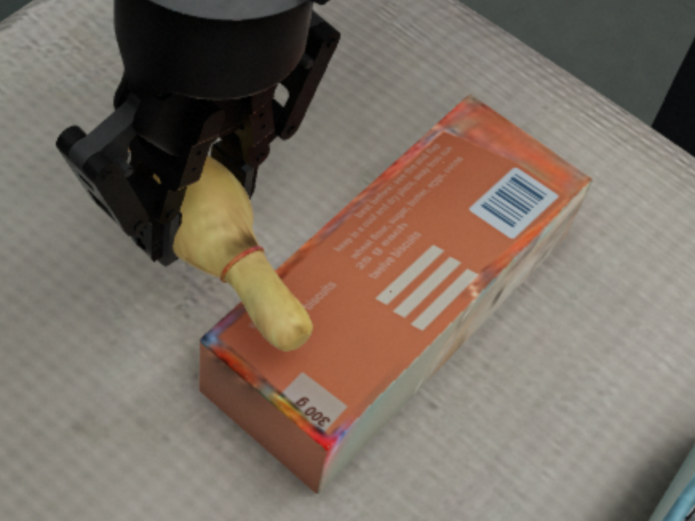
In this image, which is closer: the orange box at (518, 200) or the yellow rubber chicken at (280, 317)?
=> The yellow rubber chicken is nearer the lens.
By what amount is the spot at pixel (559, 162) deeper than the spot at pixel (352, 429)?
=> By about 95 millimeters.
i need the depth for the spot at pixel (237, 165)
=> The camera is 576 millimeters from the spot at pixel (237, 165).
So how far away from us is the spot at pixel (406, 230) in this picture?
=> 662 millimeters.
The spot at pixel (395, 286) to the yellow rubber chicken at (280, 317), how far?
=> 105 millimeters
